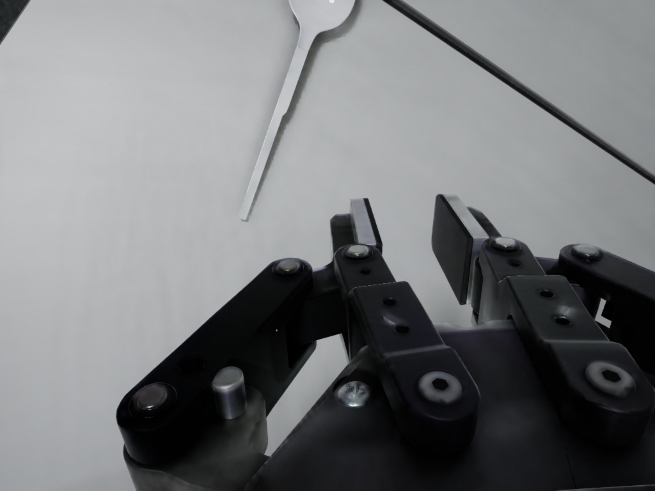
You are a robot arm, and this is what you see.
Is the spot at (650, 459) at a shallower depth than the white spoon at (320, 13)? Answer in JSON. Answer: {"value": true}
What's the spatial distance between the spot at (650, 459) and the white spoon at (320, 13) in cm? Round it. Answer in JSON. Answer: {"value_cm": 26}
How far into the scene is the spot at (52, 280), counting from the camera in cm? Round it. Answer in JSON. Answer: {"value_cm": 22}
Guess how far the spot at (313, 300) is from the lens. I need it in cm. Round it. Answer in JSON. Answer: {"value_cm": 12}
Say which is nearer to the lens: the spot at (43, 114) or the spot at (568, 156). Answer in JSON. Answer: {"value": "spot at (43, 114)"}
